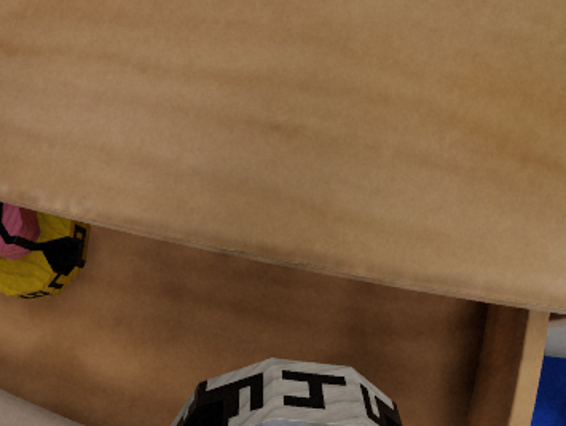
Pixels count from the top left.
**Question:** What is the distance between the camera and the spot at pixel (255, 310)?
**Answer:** approx. 22 cm

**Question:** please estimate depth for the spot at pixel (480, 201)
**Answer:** approx. 14 cm

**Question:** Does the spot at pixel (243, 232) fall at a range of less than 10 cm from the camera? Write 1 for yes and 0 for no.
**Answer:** 0

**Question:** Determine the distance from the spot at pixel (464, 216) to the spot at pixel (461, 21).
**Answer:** approx. 7 cm

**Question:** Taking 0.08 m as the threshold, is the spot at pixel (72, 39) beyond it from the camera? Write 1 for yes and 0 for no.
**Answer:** 1

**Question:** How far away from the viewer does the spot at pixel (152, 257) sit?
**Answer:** approx. 23 cm

